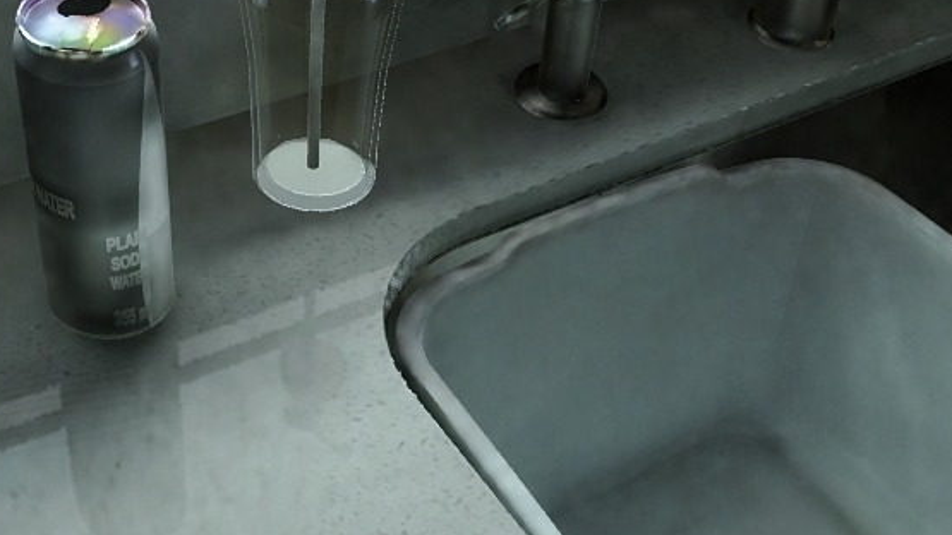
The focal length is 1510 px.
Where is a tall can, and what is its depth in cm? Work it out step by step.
Position in the image: (102, 108)
Opposite edges: (29, 167), (166, 149)
Apparent size = sqrt((166 - 29)**2 + (167 - 149)**2) = 138 px
Real size ~ 5.7 cm
Depth = focal length * real size / apparent size = 1510 * 5.7 / 138 = 62.4 cm
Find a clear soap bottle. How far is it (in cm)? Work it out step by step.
Position in the image: (304, 64)
Opposite edges: (240, 11), (400, 11)
Apparent size = 400 - 240 = 160 px
Real size ~ 7.4 cm
Depth = focal length * real size / apparent size = 1510 * 7.4 / 160 = 69.8 cm
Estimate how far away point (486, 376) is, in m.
0.81
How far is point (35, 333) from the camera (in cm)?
68.9
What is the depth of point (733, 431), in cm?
93.6
